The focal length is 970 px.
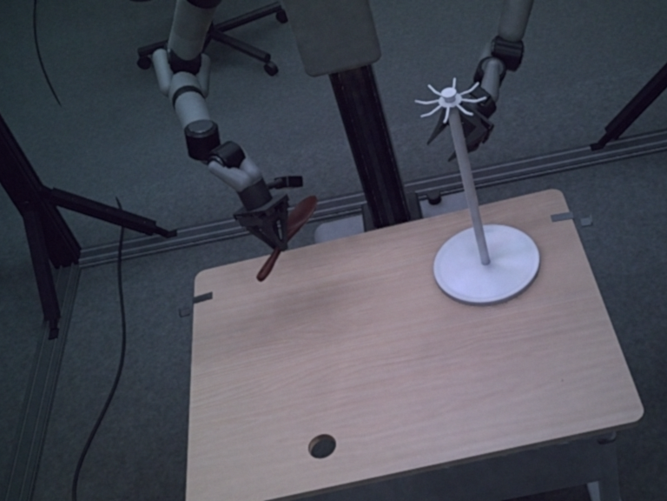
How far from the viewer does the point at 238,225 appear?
3.121m

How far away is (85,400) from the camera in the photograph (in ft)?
9.126

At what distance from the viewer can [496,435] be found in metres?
1.638

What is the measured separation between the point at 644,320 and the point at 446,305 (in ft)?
2.827

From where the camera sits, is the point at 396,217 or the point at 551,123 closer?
the point at 396,217

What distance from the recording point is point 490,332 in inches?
70.66

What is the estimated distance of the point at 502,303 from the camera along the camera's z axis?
1836 mm

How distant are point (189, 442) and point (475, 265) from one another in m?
0.639

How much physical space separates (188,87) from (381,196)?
28.06 inches

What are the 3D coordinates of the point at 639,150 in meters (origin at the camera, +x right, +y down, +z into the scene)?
(0.926, -0.301, 2.911)

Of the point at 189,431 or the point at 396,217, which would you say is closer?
the point at 189,431

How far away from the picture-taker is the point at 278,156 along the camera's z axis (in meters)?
3.355

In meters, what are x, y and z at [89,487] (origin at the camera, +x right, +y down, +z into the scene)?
(-0.633, 0.616, 2.562)

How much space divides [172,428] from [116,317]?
0.502 m

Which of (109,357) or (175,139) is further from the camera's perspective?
(175,139)

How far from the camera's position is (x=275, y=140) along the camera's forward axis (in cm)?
342.6

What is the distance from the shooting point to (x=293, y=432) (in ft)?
5.733
